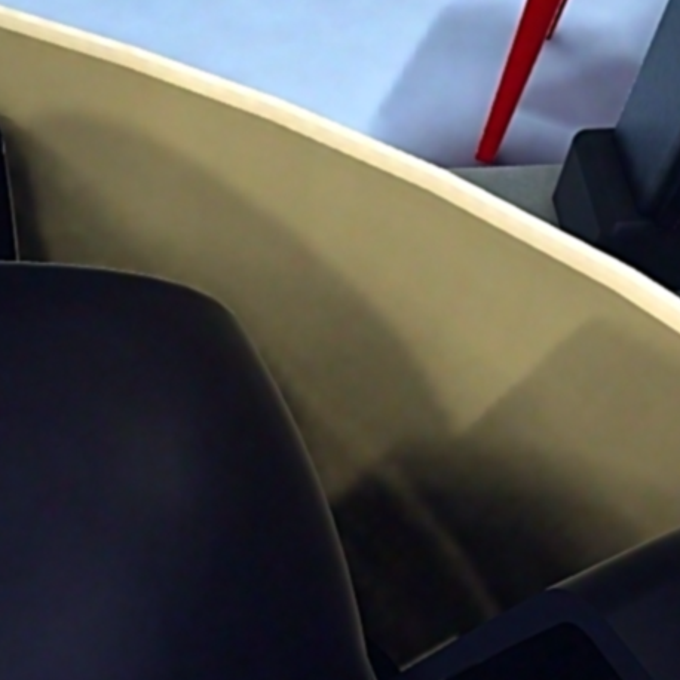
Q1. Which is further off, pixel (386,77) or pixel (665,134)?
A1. pixel (386,77)

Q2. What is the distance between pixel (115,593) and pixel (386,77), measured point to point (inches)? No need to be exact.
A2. ~45 inches

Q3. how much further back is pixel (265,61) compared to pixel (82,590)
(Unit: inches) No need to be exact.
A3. ~42 inches

